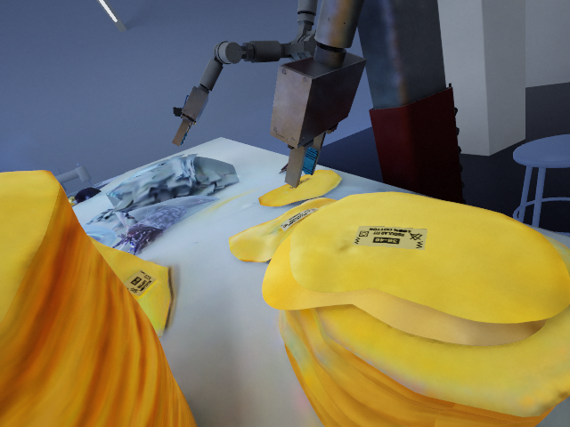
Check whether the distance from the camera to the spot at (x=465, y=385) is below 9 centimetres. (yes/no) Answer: No
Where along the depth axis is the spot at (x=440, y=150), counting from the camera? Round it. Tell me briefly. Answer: About 64 centimetres.
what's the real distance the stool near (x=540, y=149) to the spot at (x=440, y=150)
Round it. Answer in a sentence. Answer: I'd say 77 centimetres.
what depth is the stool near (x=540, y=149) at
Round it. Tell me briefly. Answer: Approximately 108 centimetres.
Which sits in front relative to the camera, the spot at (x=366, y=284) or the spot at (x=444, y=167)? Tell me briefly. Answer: Going with the spot at (x=366, y=284).
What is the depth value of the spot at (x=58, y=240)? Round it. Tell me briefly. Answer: 12 centimetres.
